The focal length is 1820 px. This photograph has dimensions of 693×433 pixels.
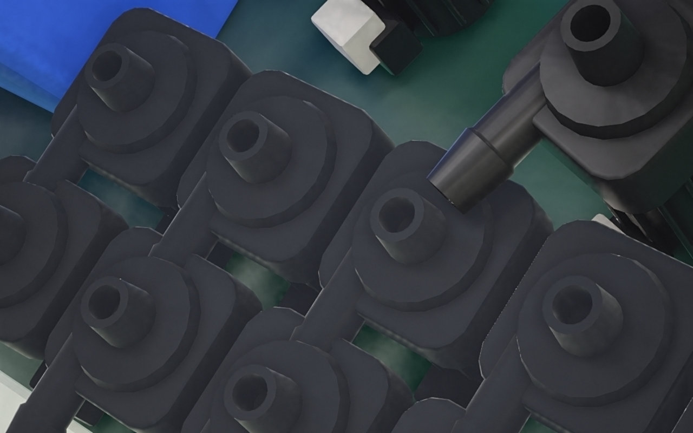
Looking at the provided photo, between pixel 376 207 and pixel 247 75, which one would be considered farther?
pixel 247 75

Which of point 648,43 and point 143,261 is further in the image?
point 143,261

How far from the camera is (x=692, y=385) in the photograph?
353mm

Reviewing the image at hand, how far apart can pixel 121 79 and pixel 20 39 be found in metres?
0.034

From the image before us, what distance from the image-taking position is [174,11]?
0.476 meters

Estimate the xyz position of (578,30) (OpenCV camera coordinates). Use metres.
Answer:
(0.045, -0.036, 0.351)

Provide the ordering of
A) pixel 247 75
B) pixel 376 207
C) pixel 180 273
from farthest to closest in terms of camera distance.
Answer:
pixel 247 75, pixel 180 273, pixel 376 207

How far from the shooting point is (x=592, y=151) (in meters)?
0.355

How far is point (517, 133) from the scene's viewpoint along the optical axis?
0.364m

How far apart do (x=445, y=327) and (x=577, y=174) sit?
41 millimetres

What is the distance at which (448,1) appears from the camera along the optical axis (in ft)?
1.462

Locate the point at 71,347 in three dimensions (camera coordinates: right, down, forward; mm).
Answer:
(-61, 29, 407)

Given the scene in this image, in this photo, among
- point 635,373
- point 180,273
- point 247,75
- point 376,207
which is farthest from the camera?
point 247,75

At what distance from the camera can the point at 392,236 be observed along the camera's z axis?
368 millimetres

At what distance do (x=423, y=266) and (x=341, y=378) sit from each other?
28mm

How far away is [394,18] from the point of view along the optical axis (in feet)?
1.471

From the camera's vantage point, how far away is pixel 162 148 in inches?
16.53

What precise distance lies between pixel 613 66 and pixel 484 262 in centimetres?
5.0

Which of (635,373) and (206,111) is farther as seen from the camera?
(206,111)

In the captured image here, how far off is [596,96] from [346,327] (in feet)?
0.238

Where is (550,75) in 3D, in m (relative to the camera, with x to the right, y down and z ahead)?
(0.040, -0.028, 0.361)

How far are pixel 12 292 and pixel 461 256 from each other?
110 mm

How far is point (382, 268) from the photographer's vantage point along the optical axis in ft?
1.241
